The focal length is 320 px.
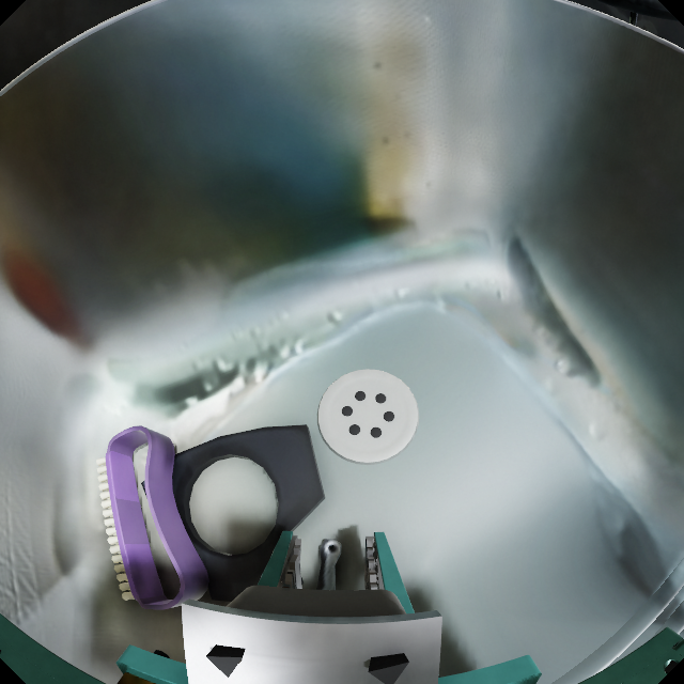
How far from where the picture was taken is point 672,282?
11.1cm

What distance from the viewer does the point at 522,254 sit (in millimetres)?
202

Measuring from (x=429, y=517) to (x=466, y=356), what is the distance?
9.5cm

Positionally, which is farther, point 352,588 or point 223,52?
point 352,588

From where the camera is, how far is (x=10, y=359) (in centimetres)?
11.6

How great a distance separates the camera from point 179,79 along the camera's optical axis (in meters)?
0.09

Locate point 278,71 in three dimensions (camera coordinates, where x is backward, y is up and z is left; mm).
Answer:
(-107, 123, 29)

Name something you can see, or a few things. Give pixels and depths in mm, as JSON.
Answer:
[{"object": "purple brush", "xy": [122, 465], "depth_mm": 145}, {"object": "grey plate", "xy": [286, 475], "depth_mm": 146}, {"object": "slim grey bracket", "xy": [331, 560], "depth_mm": 123}]

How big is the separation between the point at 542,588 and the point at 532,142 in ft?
0.79

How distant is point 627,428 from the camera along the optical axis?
13.7cm

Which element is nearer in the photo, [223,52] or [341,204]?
[223,52]

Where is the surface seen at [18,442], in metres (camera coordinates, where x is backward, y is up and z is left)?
(-0.115, -0.061, 0.194)

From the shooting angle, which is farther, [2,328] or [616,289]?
[616,289]

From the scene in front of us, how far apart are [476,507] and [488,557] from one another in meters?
0.03

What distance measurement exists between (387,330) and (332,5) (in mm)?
183

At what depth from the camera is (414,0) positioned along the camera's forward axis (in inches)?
3.43

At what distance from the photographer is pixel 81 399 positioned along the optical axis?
0.16 metres

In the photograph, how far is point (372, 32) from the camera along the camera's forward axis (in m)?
0.10
